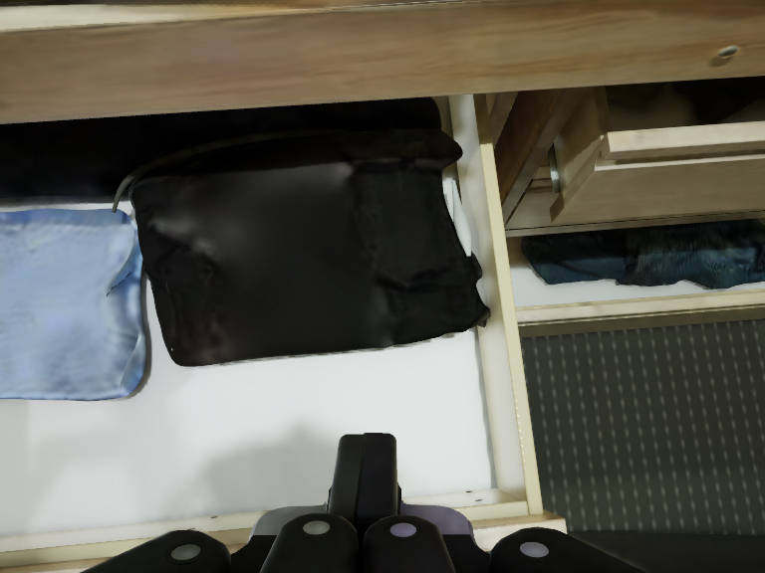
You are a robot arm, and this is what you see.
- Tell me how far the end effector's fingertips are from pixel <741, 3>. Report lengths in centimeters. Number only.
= 40.4
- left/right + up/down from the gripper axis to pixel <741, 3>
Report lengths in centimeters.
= right 22.2 and up 16.5
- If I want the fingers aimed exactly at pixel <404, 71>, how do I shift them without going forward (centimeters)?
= right 1.8 and up 13.1
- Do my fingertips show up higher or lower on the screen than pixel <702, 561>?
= higher
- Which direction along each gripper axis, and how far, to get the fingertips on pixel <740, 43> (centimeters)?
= right 24.4, up 14.9 and forward 33.6
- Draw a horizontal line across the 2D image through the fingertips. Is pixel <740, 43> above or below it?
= above
